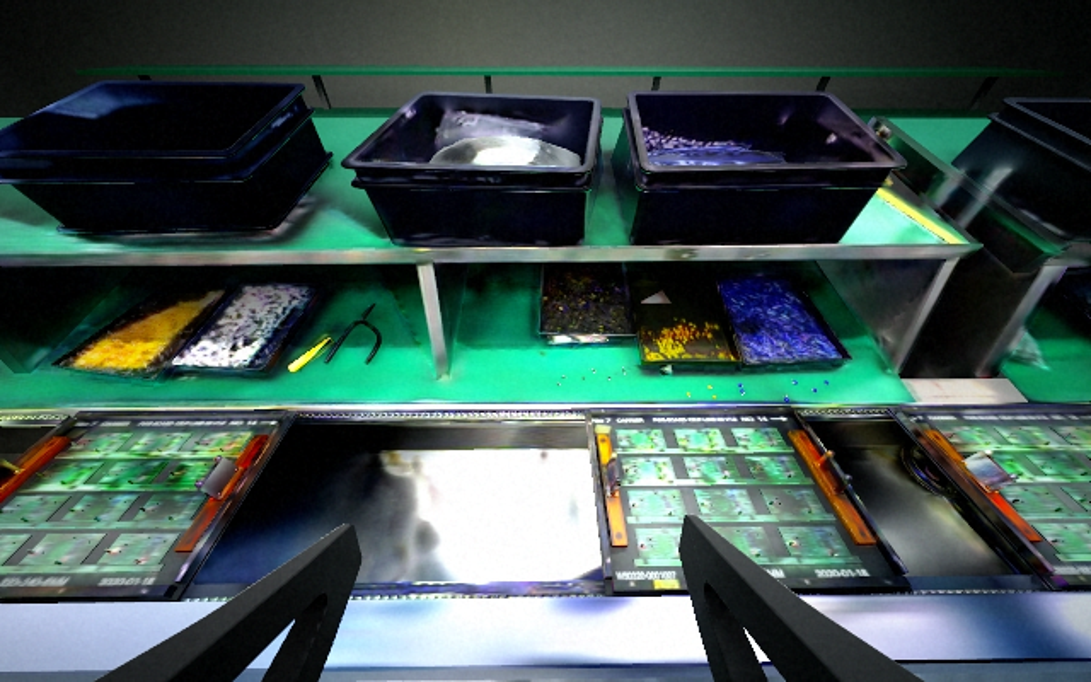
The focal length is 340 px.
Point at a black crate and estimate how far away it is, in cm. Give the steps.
Position in the image: (561, 219)
Opposite edges: (342, 167), (603, 167)
Apparent size = 603 − 342 = 261 px
Real size ≈ 31.6 cm
Depth = focal length × real size / apparent size = 340 × 31.6 / 261 = 41.2 cm
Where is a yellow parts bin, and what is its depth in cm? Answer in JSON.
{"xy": [125, 338], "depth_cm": 59.1}
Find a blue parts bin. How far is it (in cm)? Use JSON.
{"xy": [776, 307], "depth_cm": 64.2}
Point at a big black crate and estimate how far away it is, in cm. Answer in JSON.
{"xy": [812, 181], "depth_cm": 42.1}
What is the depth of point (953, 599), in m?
0.351
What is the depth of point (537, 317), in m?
0.638
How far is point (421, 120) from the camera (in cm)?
52.1
